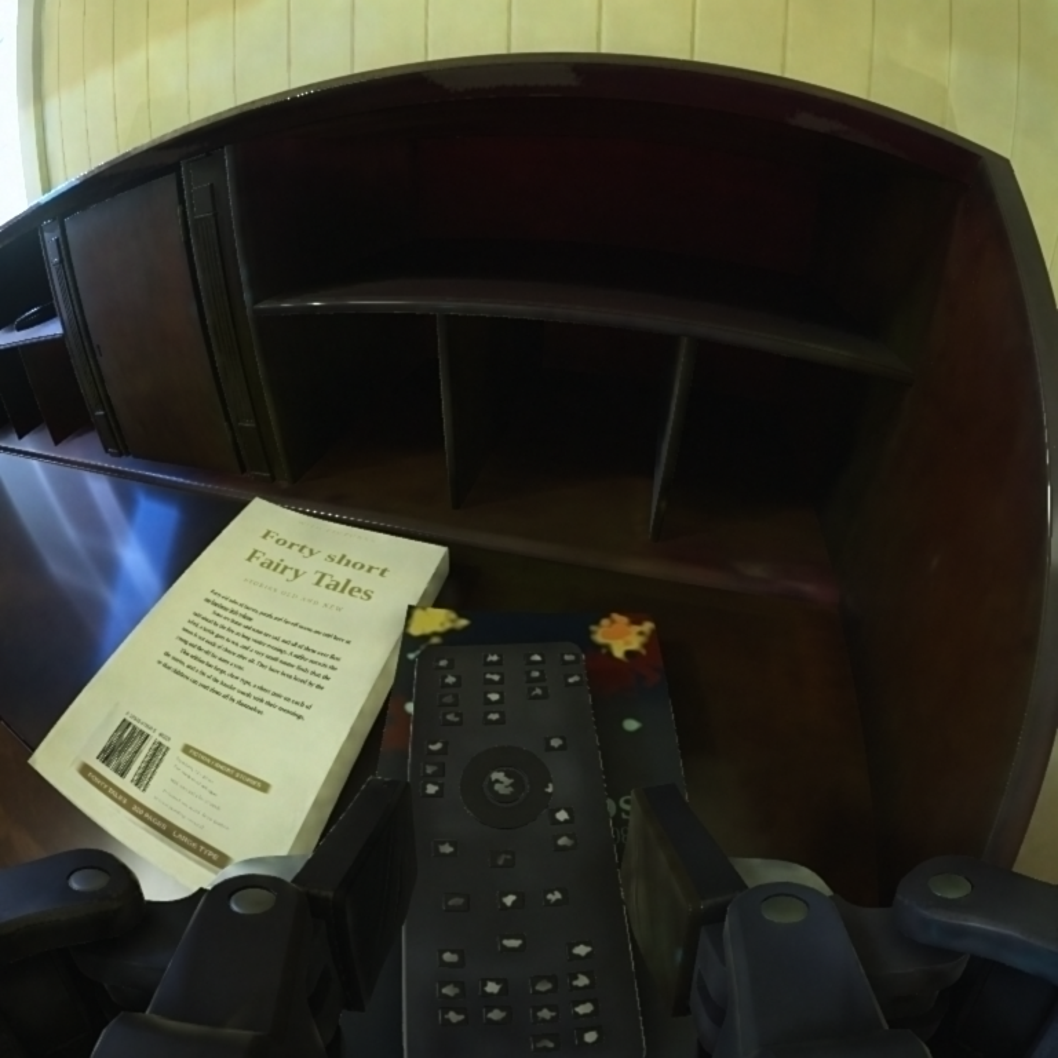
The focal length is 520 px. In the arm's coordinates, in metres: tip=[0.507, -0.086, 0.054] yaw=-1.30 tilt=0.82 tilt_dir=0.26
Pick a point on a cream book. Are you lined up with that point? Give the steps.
Cream book: pixel (245, 628)
Going straight down, the gripper lands at: (518, 884)
Error right in the image ≈ -0.129 m
Error up in the image ≈ 0.107 m
Image right, in the arm's axes = (cos(yaw), sin(yaw)) = (cos(-1.30), sin(-1.30)) = (0.267, -0.964)
Image up, in the arm's axes = (-sin(yaw), cos(yaw)) = (0.964, 0.267)
Move = error right * image right + error up * image up = -0.129 * (0.267, -0.964) + 0.107 * (0.964, 0.267) = (0.069, 0.153) m
New position = tip + move = (0.507, -0.086) + (0.069, 0.153) = (0.576, 0.067) m
Length of the move = sqrt(0.069^2 + 0.153^2) = 0.168 m
Lined up (within 0.02 m)? 0.168 >= 0.02, so no
